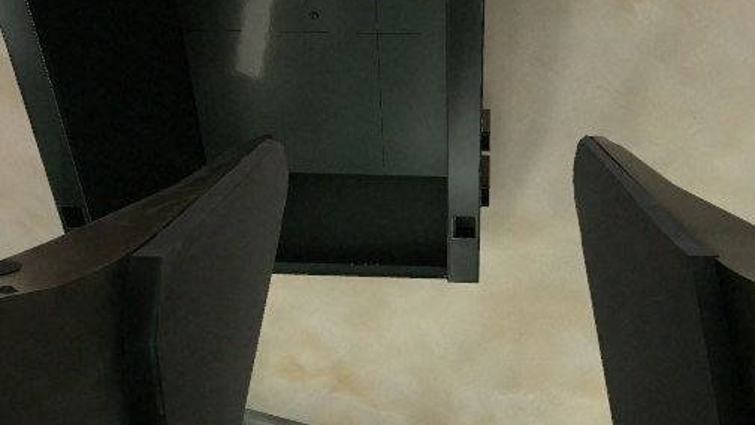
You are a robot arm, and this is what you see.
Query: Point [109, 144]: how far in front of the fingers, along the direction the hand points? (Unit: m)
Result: About 0.035 metres
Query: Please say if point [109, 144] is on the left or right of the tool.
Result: Left
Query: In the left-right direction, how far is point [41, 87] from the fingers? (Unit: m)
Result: Left by 0.103 metres
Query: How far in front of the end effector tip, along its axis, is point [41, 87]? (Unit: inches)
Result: About 1.3 inches
